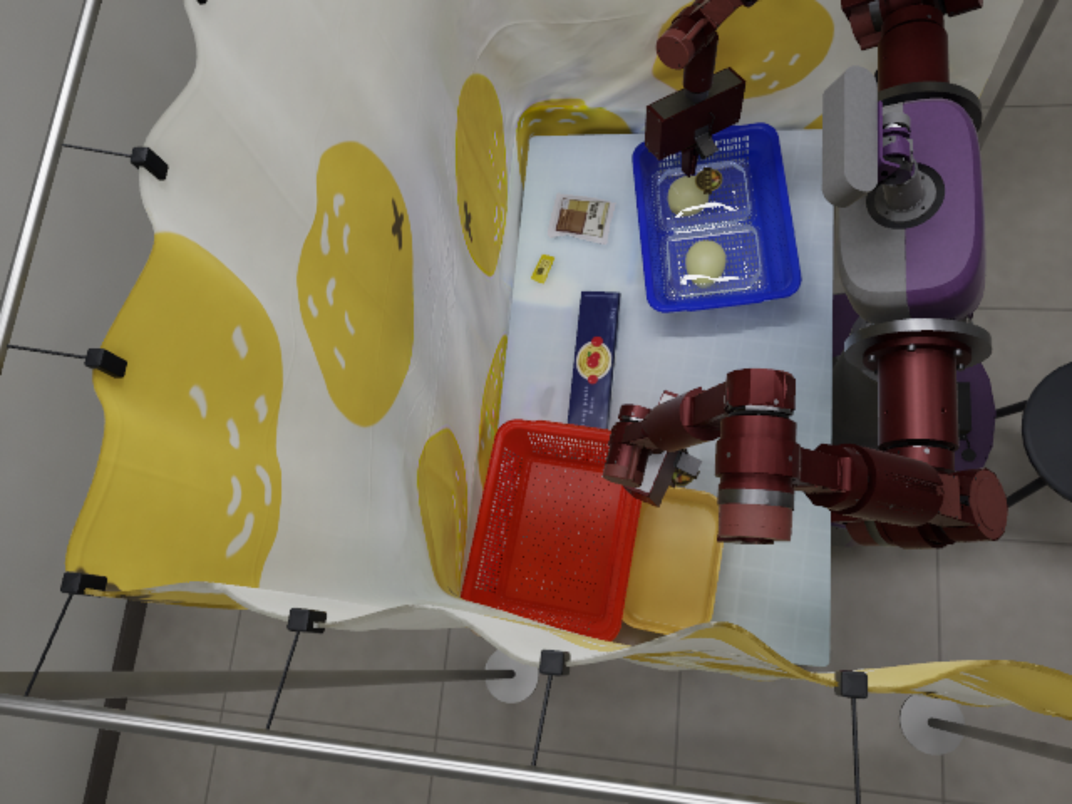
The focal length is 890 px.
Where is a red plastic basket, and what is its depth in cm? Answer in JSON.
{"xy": [623, 520], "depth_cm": 154.0}
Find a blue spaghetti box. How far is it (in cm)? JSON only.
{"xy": [593, 377], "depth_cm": 162.6}
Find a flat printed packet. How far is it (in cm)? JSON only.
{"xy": [572, 218], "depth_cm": 174.2}
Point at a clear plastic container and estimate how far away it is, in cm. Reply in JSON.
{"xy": [732, 265], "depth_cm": 159.1}
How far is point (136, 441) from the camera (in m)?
0.634
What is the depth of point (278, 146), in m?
0.819
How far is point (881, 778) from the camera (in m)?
2.039
